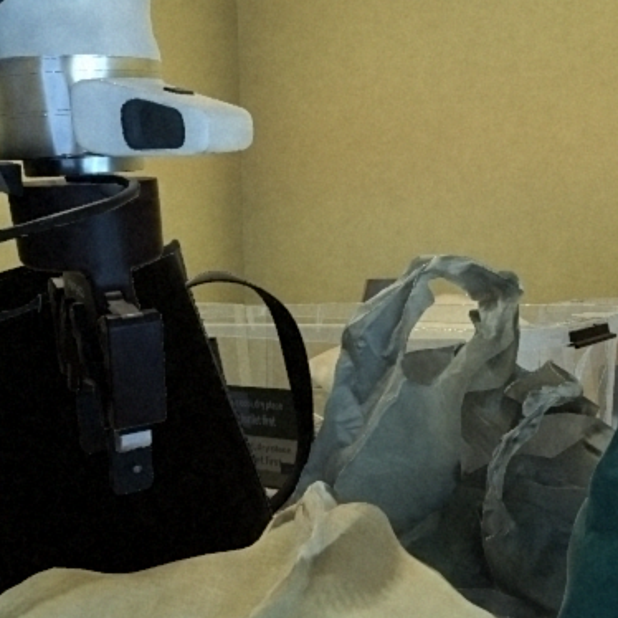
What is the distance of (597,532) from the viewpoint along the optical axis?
369mm

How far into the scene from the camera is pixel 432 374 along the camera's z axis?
640 mm

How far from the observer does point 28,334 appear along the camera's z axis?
1.786 ft

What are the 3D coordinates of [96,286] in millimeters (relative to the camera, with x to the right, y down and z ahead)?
(-107, -11, 421)

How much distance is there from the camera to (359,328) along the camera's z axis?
646 mm

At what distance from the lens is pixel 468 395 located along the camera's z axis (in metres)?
0.620

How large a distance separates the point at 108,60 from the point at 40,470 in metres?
0.280

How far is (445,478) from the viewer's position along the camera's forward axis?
577 millimetres

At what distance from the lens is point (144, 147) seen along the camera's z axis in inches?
15.58

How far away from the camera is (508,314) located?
2.008 feet

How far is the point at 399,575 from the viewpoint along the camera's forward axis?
380 mm

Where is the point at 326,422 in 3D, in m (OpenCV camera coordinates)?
(0.014, 0.088, 0.639)

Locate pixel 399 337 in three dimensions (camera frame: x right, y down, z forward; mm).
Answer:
(68, 22, 619)

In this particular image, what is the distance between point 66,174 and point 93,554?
0.267m

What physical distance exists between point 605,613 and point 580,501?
0.720ft
